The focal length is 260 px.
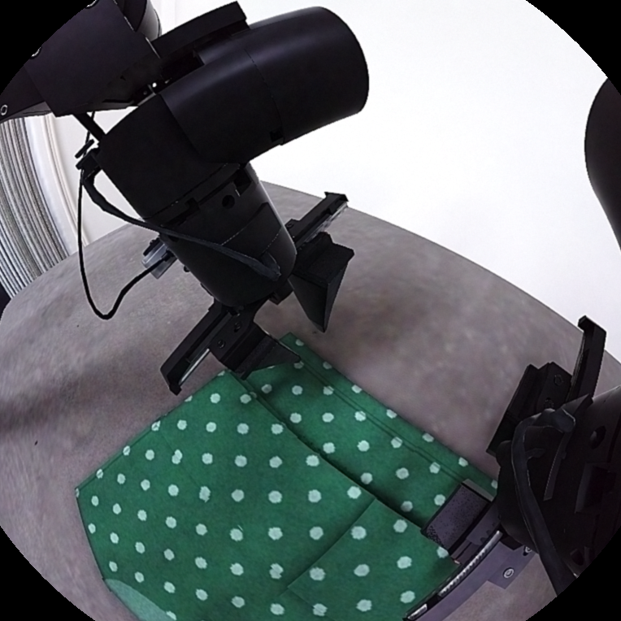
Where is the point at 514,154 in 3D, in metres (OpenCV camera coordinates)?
(0.273, -0.209, 0.228)

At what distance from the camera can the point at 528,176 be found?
228 mm

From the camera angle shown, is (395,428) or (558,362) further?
(558,362)

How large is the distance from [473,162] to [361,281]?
0.816 feet

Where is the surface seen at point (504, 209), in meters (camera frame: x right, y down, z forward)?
(0.278, -0.145, 0.281)

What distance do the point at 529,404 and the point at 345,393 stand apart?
14.3 centimetres

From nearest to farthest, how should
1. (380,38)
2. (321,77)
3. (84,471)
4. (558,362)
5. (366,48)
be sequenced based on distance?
(321,77) < (84,471) < (558,362) < (380,38) < (366,48)

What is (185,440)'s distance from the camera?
0.164 m

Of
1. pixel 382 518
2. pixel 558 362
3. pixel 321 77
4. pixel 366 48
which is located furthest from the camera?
pixel 366 48

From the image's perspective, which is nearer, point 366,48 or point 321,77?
point 321,77

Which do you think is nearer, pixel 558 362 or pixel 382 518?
pixel 382 518

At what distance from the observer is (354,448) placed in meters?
0.169

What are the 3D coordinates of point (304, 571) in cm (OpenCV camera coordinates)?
(-0.4, 15.2, 9.7)

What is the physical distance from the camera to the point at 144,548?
10.0cm

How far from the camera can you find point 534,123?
0.591 feet

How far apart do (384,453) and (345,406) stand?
0.049 metres

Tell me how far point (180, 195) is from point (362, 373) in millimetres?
197

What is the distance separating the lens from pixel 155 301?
0.978ft

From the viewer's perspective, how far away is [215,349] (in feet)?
0.447

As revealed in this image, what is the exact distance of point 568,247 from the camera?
0.738 feet

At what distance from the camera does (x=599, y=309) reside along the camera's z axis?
21.0cm

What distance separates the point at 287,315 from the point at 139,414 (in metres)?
0.181

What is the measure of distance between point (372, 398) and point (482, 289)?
24.0cm
